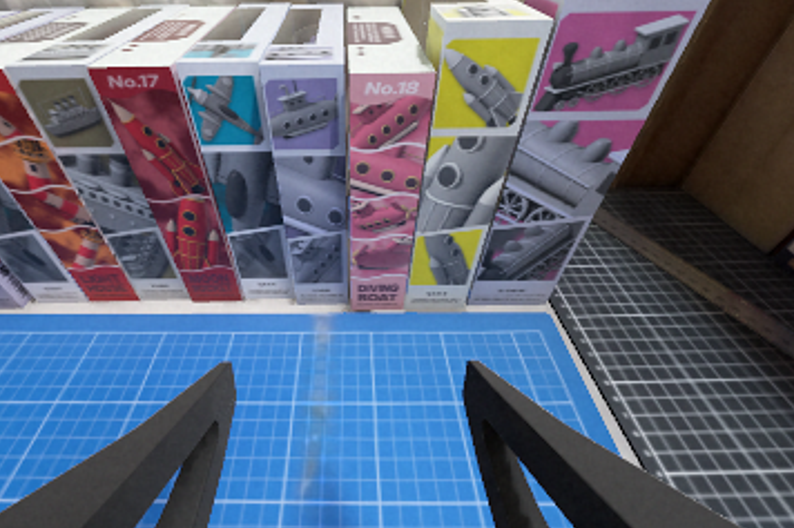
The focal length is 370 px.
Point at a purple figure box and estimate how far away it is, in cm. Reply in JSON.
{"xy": [306, 30], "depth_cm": 22.2}
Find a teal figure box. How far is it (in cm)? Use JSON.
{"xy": [237, 159], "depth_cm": 21.0}
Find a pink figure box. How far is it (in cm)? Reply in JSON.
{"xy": [382, 250], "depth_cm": 24.0}
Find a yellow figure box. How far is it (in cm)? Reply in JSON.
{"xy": [467, 105], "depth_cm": 17.9}
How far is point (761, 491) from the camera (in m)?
0.189
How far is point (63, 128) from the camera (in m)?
0.197
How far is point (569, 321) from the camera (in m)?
0.268
